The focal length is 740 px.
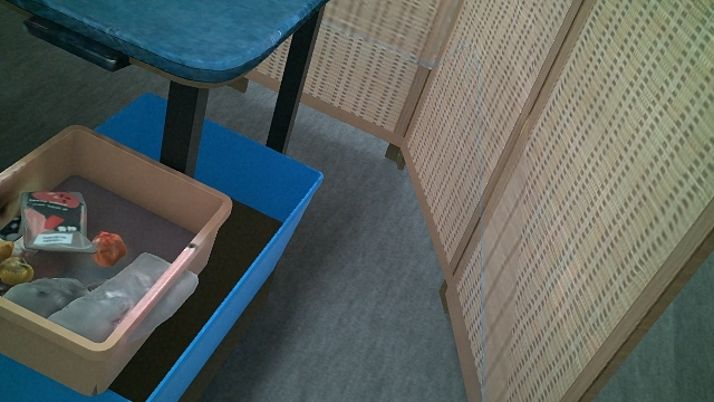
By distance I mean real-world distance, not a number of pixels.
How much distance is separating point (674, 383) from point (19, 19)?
74.75 inches

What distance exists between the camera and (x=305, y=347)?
144.7 cm

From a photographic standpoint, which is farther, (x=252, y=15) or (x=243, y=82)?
(x=243, y=82)

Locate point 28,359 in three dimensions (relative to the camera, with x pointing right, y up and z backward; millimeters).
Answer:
(-377, -181, -852)

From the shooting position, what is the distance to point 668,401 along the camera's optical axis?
5.275ft

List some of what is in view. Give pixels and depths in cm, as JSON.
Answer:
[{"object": "peach storage crate", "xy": [97, 355], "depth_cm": 78.1}]

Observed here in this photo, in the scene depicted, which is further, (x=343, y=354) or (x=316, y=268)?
(x=316, y=268)

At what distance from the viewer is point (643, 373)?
1651 mm

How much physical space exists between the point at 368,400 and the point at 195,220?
21.71 inches

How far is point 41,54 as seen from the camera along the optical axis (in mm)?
1937

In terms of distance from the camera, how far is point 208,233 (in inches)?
37.50

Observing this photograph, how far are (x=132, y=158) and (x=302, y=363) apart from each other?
0.574 m

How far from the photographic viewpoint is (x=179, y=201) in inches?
40.91

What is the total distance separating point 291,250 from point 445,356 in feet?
1.326

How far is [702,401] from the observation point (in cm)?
163.6

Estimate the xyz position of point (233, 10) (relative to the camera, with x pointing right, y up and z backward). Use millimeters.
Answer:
(-152, 234, -913)

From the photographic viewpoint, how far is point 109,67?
0.821 metres

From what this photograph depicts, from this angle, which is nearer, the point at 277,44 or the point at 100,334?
the point at 100,334
